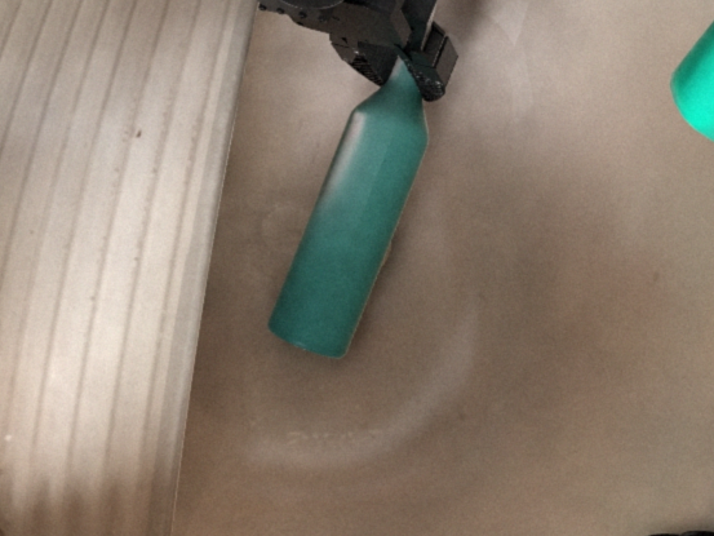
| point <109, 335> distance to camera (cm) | 33.8 |
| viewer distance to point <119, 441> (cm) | 32.9 |
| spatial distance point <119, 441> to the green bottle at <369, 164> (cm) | 25.2 |
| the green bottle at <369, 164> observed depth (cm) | 46.2 |
